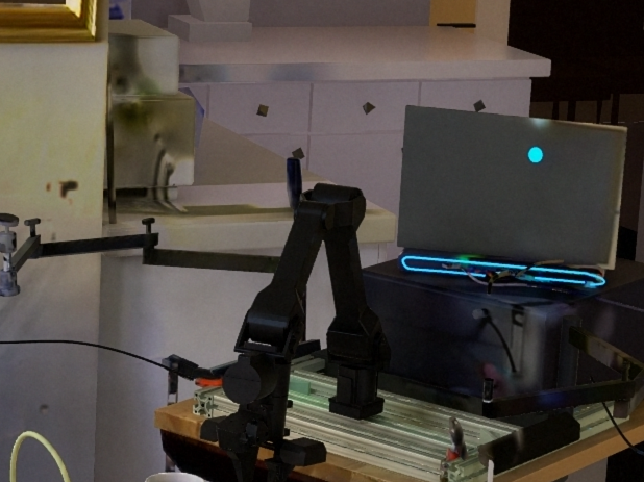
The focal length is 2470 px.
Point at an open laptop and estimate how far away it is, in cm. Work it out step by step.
Pixel: (528, 216)
Opposite edges: (400, 187), (619, 207)
Apparent size = √((619 - 400)² + (207 - 187)²) = 220 px
Physical size ≈ 35.7 cm
Depth = focal length × physical size / apparent size = 2470 × 35.7 / 220 = 400.8 cm
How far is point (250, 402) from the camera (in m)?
3.352
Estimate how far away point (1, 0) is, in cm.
436.3
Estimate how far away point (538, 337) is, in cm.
382.6
